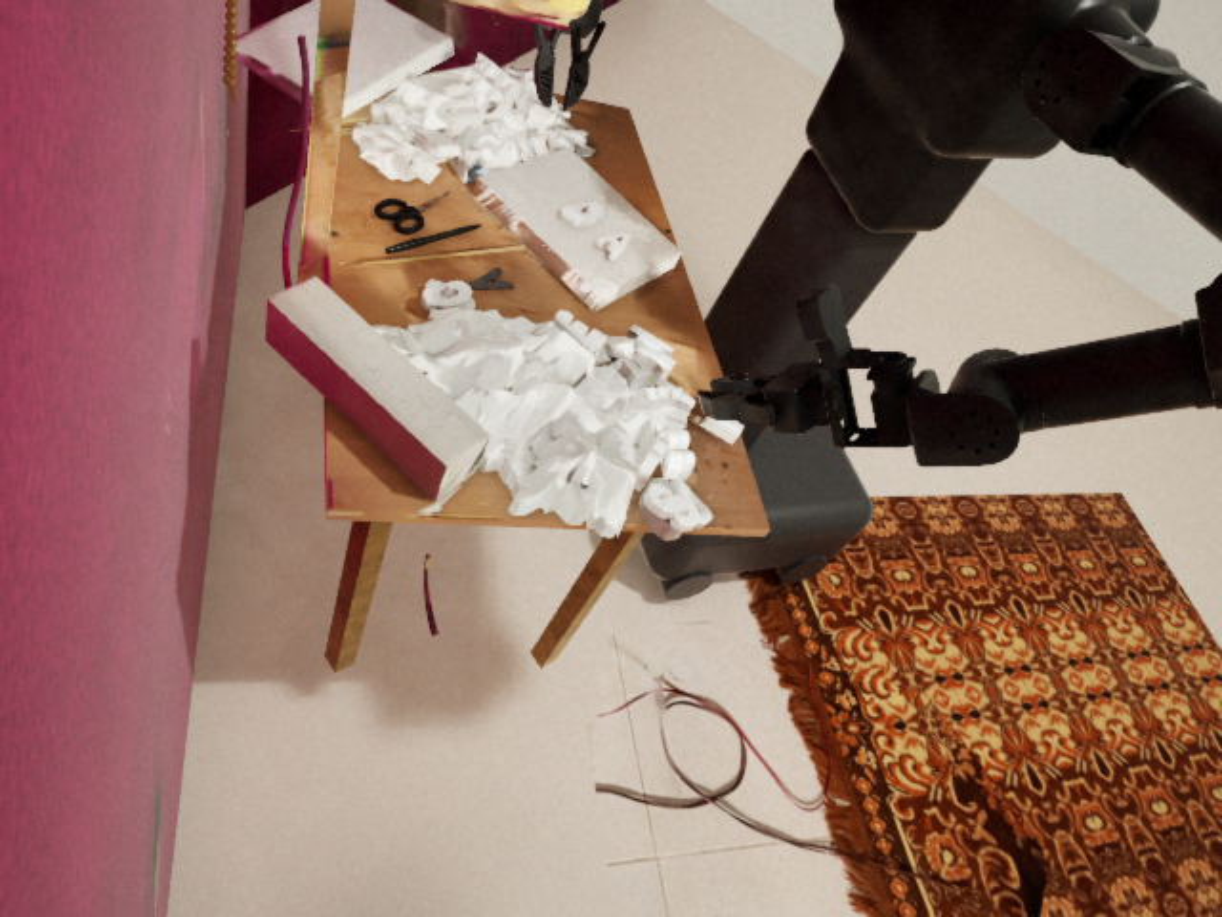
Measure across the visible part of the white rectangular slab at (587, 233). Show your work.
Real span ≈ 25.5 cm
Opposite edges: (516, 164), (641, 285)
Span in the image = √((641 − 516)² + (285 − 164)²) = 174 px
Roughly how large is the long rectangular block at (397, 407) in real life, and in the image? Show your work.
Real span ≈ 27.5 cm
Opposite edges: (278, 294), (469, 475)
Span in the image = √((469 − 278)² + (475 − 294)²) = 263 px
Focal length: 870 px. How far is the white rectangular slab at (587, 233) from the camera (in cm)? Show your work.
Depth = focal length × real span / span in the image = 870 × 25.5 / 174 = 127.5 cm
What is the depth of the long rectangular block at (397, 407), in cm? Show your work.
Depth = focal length × real span / span in the image = 870 × 27.5 / 263 = 91.0 cm
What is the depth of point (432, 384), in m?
0.906
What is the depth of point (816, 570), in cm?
181.7
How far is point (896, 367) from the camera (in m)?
0.887
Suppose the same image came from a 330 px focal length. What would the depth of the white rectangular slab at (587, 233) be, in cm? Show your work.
Depth = focal length × real span / span in the image = 330 × 25.5 / 174 = 48.4 cm
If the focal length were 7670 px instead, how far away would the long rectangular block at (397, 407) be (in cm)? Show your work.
Depth = focal length × real span / span in the image = 7670 × 27.5 / 263 = 802.0 cm
